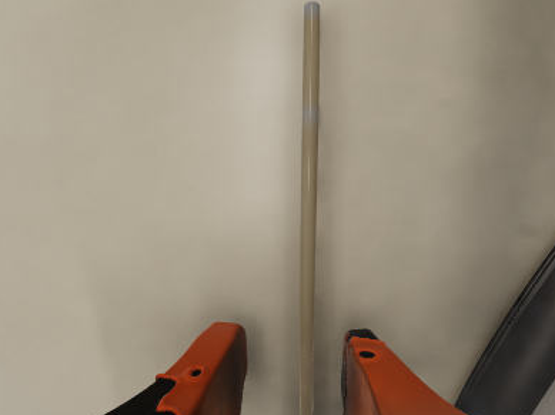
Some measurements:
Operator: Do we move right or left to line up with the surface at (358, 277)?
Robot: Right
Operator: Calculate the end-effector-frame translation, excluding approach, that aligns the gripper with the surface at (19, 39). (in cm) A rough figure will do.
Robot: Left by 11 cm / up by 11 cm
Operator: in gripper-cam coordinates, is the surface at (358, 277) an up move or a down move?
Robot: Up
Operator: By how much should the gripper move forward to bring its tips level with the surface at (358, 277)? (in cm) A rough figure will do.
Robot: 2 cm
